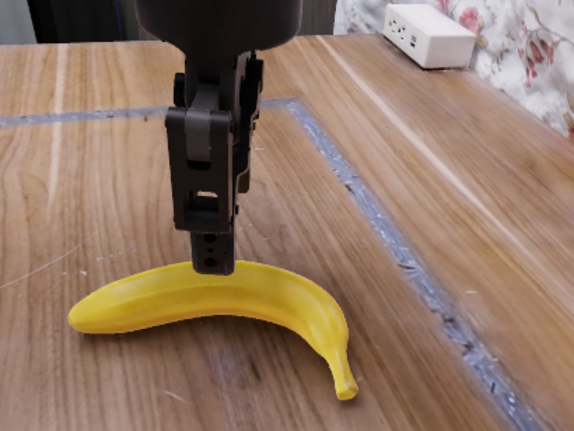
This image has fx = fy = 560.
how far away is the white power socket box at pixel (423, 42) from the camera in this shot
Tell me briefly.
Maybe 72.9 centimeters.
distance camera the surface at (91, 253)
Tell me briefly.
Looks like 41.5 centimeters.
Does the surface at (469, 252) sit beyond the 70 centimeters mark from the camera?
No.
